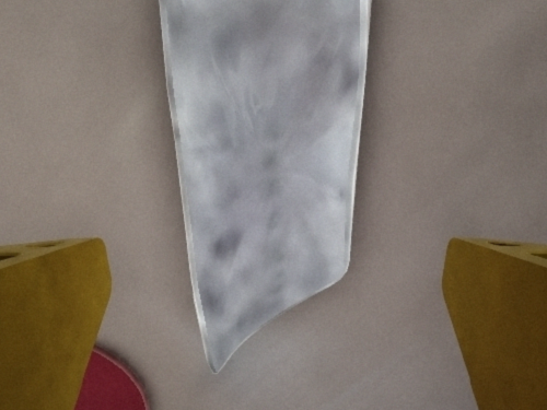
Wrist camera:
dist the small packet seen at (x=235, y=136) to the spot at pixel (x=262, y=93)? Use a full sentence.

The segment joining the small packet seen at (x=235, y=136) and the spot at pixel (x=262, y=93) has a length of 14 mm.

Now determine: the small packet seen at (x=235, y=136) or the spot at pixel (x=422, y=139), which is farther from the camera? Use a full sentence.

Between the small packet seen at (x=235, y=136) and the spot at pixel (x=422, y=139), the object deeper in the scene is the spot at pixel (x=422, y=139).

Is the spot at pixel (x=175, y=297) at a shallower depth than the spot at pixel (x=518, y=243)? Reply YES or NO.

NO.

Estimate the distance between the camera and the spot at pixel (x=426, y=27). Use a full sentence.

The spot at pixel (x=426, y=27) appears at a camera distance of 121 mm.

